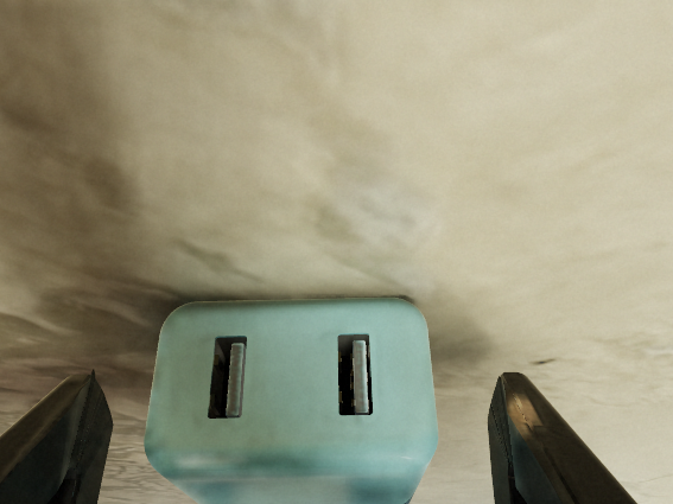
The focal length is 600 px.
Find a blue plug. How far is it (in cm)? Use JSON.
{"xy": [344, 410], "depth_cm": 9.1}
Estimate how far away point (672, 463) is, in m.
0.204
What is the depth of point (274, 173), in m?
0.067
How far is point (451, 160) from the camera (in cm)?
6.6
